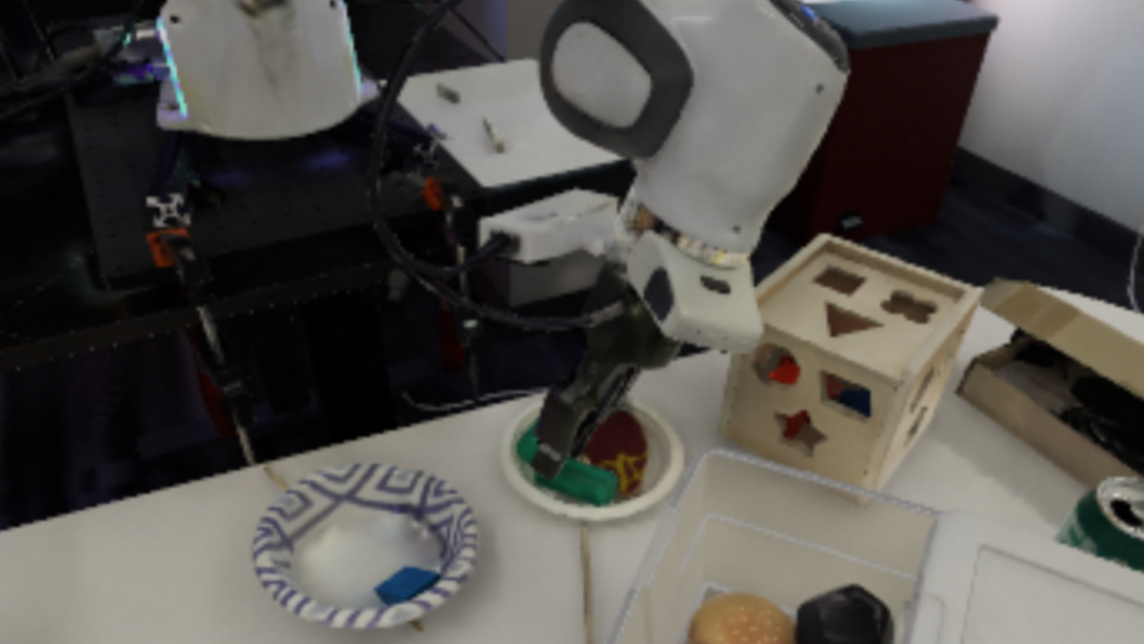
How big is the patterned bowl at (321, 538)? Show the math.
Real size ≈ 14.8 cm
Edges: (254, 545), (480, 545)
Size in the image = 480 - 254 = 226 px
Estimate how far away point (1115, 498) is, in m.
0.509
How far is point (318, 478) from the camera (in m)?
0.599
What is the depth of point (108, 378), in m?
1.911
